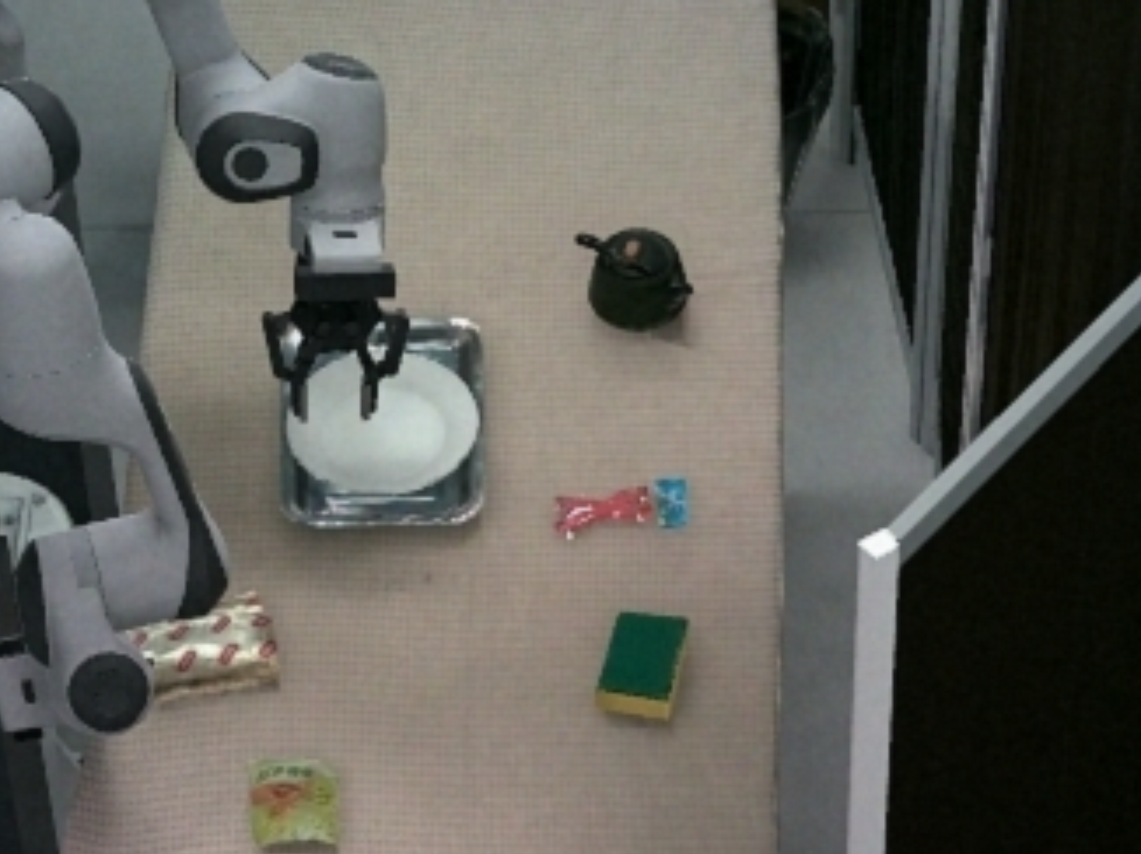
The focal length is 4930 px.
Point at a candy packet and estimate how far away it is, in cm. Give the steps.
Pixel: (663, 502)
Opposite edges: (553, 515), (685, 501)
Size in pixels = √((685 - 553)² + (515 - 501)²) = 133 px
True size ≈ 12.6 cm
Distance from the camera = focal length · true size / size in pixels = 4930 · 12.6 / 133 = 467.1 cm
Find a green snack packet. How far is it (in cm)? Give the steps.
Pixel: (278, 785)
Opposite edges: (252, 803), (338, 803)
Size in pixels = 338 - 252 = 86 px
True size ≈ 7.8 cm
Distance from the camera = focal length · true size / size in pixels = 4930 · 7.8 / 86 = 447.1 cm
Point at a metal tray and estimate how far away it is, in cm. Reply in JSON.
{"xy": [453, 341], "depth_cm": 478.2}
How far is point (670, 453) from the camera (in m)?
4.70
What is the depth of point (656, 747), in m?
4.47
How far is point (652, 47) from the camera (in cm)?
506.0
